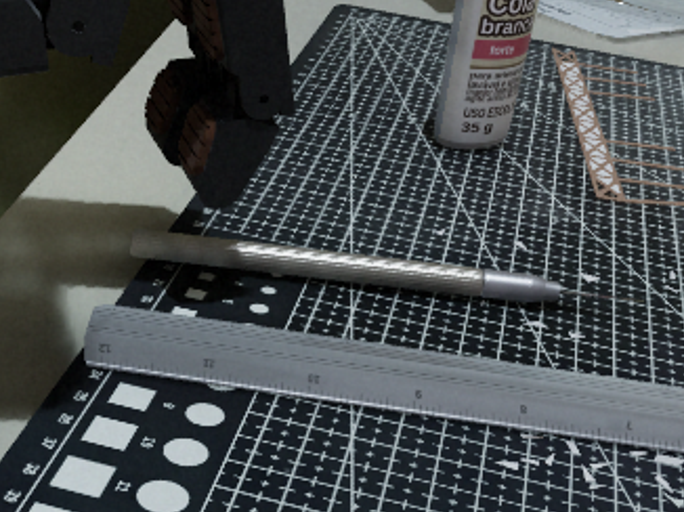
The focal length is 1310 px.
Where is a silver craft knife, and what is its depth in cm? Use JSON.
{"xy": [429, 273], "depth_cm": 36.7}
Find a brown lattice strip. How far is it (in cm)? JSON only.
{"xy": [580, 108], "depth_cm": 52.5}
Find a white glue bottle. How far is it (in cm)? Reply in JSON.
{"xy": [485, 105], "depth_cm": 46.4}
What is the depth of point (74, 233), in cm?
38.8
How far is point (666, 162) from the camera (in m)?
0.487
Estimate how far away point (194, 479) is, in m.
0.284
